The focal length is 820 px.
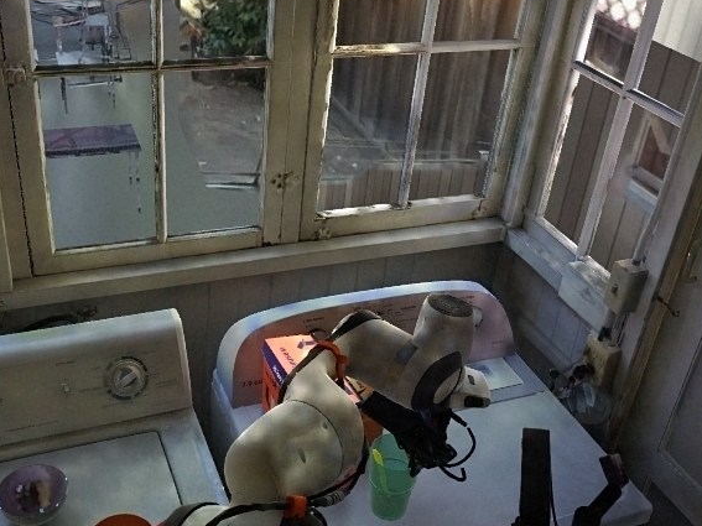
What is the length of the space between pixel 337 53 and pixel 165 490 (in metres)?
0.984

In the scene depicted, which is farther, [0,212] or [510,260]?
[510,260]

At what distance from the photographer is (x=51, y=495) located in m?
1.495

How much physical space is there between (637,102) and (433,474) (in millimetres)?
883

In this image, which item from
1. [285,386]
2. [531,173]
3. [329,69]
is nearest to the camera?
[285,386]

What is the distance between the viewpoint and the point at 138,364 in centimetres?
167.4

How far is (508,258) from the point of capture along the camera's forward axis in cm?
227.3

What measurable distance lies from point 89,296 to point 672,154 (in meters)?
1.269

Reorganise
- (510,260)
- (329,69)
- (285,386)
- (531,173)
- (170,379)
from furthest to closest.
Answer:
1. (510,260)
2. (531,173)
3. (329,69)
4. (170,379)
5. (285,386)

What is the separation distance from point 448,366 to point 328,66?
90.3 centimetres

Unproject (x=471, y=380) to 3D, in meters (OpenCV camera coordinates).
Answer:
(0.185, 0.181, 1.281)

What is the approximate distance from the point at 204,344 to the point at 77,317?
1.103 ft

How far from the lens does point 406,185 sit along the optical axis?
208.5cm

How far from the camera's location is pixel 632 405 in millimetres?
1920

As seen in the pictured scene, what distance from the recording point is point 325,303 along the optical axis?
185.2cm

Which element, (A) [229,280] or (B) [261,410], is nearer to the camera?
(B) [261,410]

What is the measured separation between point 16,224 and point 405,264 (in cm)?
97.9

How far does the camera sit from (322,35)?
69.72 inches

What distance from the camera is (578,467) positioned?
68.41 inches

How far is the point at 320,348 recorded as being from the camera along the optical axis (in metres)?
1.121

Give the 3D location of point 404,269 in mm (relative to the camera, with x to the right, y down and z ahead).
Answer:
(141, 16, 2198)

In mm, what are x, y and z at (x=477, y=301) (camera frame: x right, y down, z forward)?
(302, 92, 1987)
